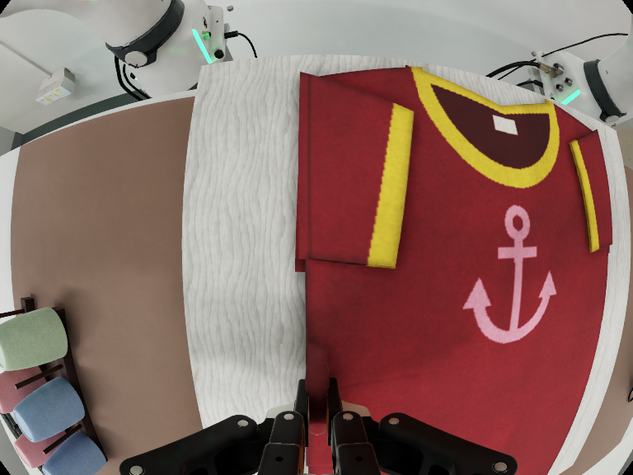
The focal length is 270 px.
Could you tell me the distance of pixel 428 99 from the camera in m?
0.15

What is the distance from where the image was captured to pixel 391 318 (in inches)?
5.72

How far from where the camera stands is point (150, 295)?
0.854ft

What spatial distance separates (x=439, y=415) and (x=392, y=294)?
102 millimetres

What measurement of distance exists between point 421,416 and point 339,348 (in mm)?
87

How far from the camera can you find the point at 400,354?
5.73 inches

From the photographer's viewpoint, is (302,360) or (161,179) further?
(161,179)

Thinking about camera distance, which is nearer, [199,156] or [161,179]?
[199,156]

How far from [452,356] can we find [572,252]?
5.39 inches

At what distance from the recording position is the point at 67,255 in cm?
26.3

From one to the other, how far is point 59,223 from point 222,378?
356mm

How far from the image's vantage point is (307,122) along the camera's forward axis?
0.15m

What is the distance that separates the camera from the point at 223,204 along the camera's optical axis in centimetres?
15.5

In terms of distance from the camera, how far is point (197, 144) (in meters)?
0.16

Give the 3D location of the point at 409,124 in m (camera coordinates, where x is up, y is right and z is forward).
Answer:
(0.069, 0.056, 0.145)

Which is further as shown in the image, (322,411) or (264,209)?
(264,209)

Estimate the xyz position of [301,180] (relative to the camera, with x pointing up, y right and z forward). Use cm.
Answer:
(3.2, -0.9, 14.7)
